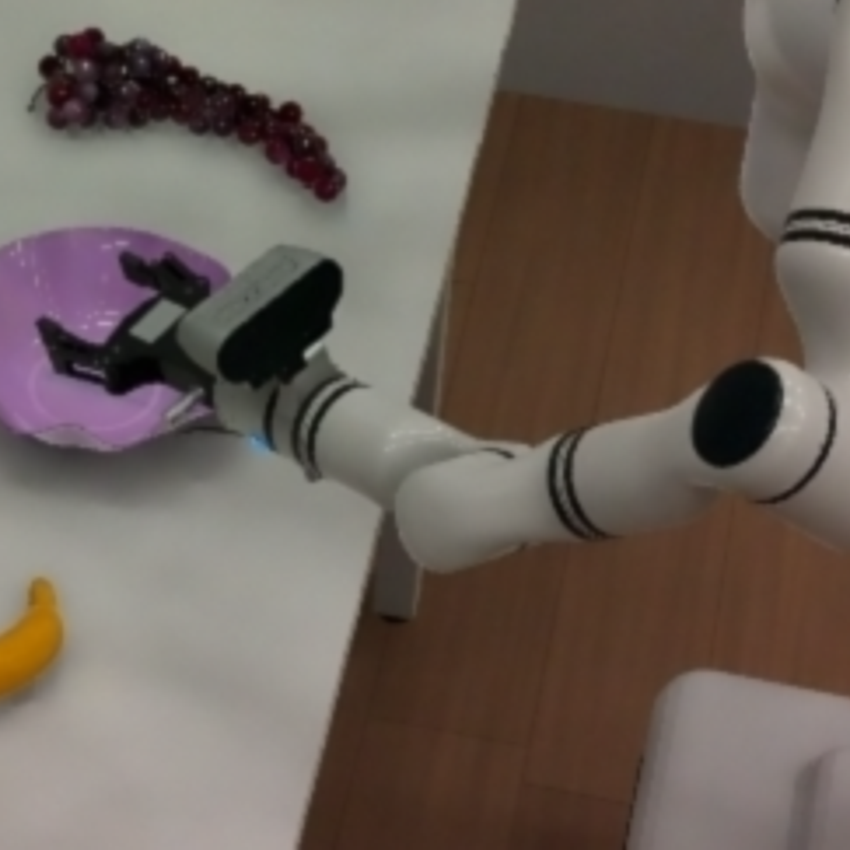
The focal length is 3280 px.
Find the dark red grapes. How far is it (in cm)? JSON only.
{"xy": [96, 85], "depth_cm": 250.6}
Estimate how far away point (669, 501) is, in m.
1.64
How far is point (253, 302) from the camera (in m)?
1.79
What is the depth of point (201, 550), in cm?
217.3
